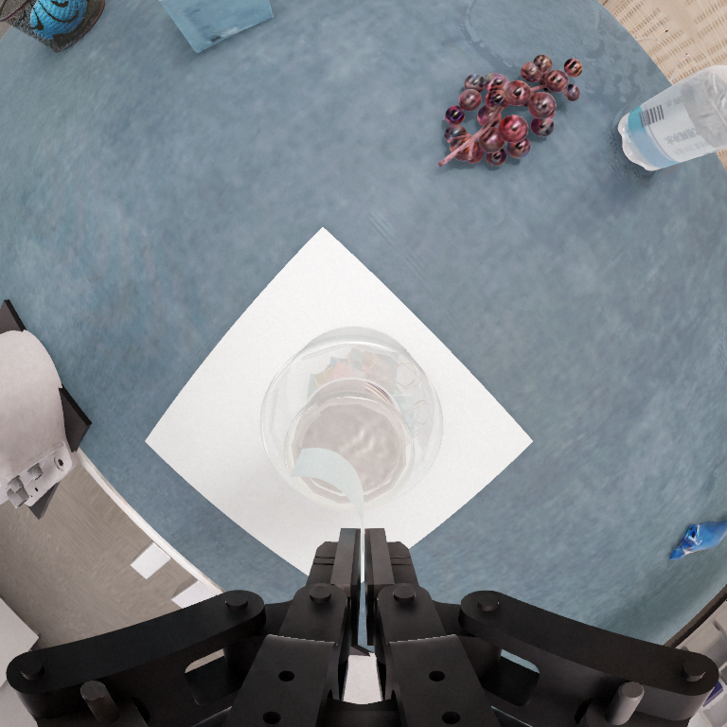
If you measured from the camera, would the pale curved strip at (308, 458) or the blue snack packet at (696, 533) be closer? the pale curved strip
What's the camera's distance to the clear water bottle at (687, 123)? 13.0 centimetres
In this picture, how far from the camera is point (494, 444)? 26.4 centimetres
I'm wondering how far point (494, 444) is from the pale curved strip at (308, 458). 20.1 centimetres
